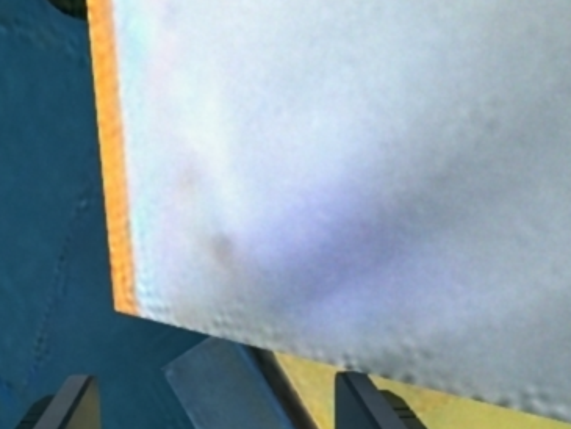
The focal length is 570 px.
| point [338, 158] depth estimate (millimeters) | 136 |
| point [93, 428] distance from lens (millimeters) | 135 |
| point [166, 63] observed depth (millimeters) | 150 |
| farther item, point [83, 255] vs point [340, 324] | point [83, 255] |
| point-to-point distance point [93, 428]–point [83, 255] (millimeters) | 110 |
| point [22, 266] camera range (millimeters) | 248 |
